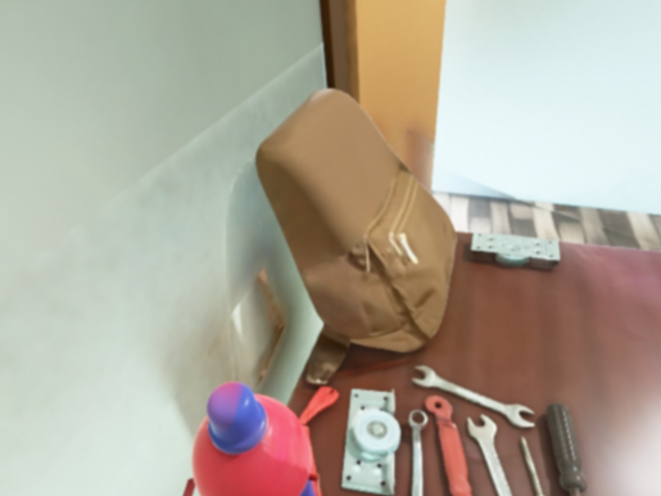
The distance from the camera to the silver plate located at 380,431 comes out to 0.432 m.
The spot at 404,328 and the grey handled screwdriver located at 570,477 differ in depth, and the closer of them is the grey handled screwdriver located at 570,477.
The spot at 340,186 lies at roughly 0.473 m from the camera.
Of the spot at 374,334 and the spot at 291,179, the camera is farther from the spot at 374,334.
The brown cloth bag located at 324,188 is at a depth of 0.448 m.
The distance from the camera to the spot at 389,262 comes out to 0.503 m.
